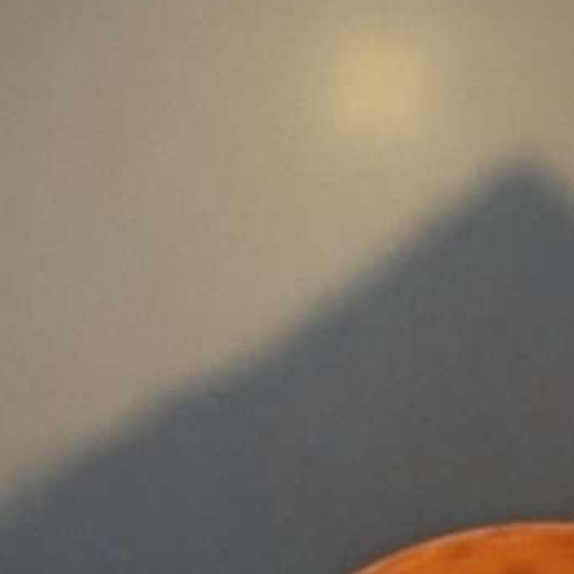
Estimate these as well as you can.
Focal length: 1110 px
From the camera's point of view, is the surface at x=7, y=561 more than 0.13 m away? Yes
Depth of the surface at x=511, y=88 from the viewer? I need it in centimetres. 17.6 cm
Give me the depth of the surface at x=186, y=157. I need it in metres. 0.181 m
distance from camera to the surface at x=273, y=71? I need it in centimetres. 17.8 cm
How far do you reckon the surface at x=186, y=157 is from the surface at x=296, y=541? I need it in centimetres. 7.0 cm
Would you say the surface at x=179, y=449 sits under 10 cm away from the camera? No
